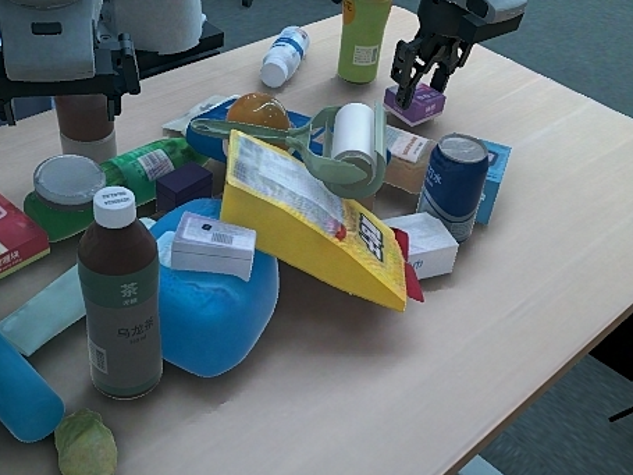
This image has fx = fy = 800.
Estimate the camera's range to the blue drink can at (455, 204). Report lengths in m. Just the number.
0.871
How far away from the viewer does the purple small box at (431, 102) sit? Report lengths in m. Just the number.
1.093
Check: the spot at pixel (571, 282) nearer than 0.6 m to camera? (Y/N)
N.
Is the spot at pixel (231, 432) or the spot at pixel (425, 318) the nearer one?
spot at pixel (231, 432)
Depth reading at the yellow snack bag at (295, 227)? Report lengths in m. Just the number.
0.735
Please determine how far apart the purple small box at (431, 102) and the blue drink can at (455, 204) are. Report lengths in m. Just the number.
0.267
